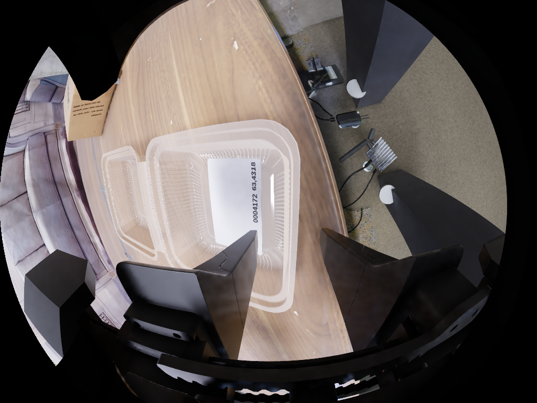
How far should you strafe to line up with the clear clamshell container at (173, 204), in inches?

4.2 inches left

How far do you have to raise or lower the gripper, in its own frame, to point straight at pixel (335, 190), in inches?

0.9 inches up

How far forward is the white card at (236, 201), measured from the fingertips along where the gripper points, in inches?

~2.1 inches

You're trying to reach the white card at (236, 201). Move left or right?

left

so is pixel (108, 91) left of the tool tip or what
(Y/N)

Y

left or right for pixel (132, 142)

left

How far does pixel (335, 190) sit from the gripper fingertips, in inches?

~2.0 inches

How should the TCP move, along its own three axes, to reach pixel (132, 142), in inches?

8.5 inches left; 2.7 inches up; 5.1 inches forward

